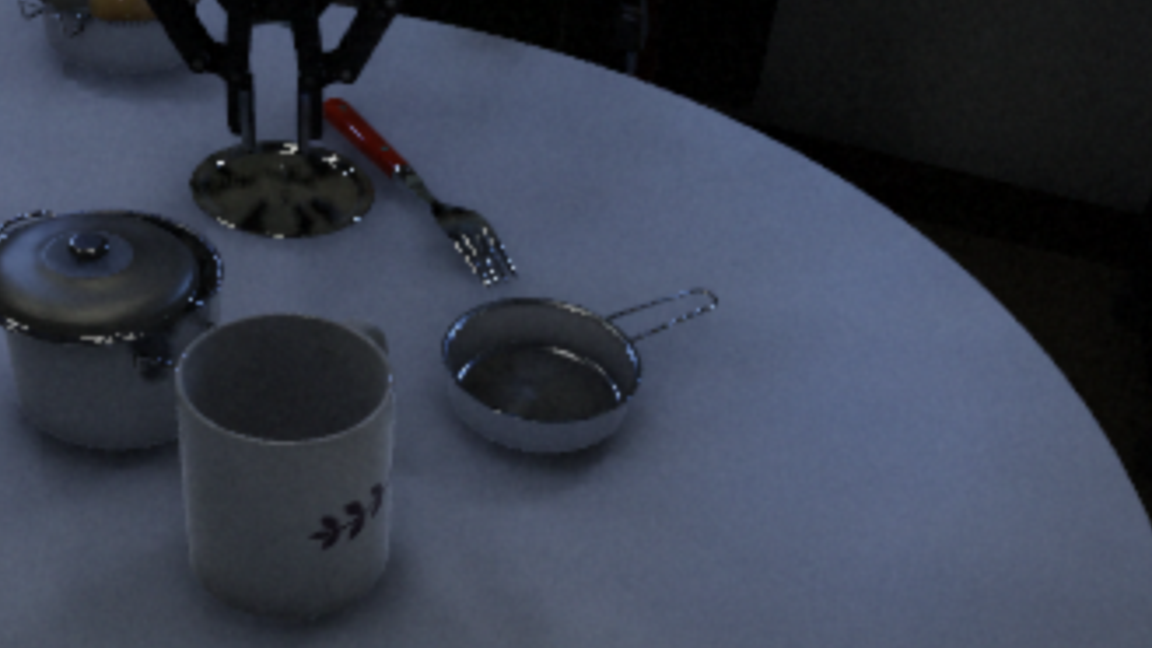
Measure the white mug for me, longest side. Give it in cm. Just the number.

12.5

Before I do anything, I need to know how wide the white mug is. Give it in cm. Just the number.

7.8

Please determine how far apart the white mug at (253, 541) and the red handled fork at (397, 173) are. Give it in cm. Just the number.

34.0

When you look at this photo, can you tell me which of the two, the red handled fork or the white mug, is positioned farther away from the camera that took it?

red handled fork

